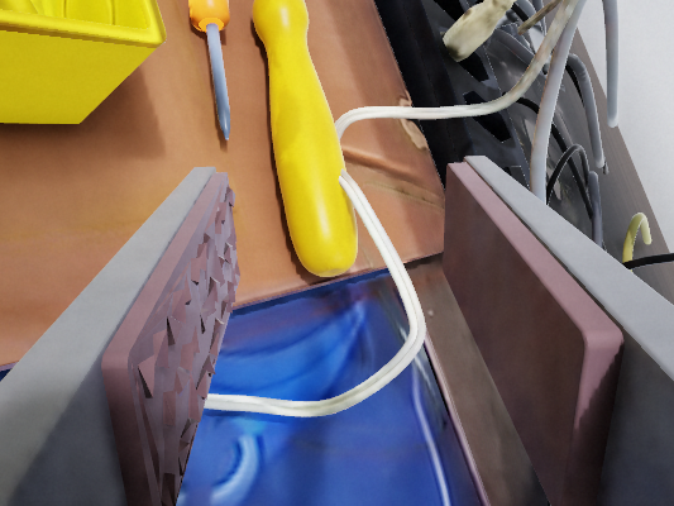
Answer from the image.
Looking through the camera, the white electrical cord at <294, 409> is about 0.17 metres away.
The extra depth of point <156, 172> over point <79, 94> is 0.03 metres.
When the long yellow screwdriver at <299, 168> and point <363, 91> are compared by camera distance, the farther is point <363, 91>.
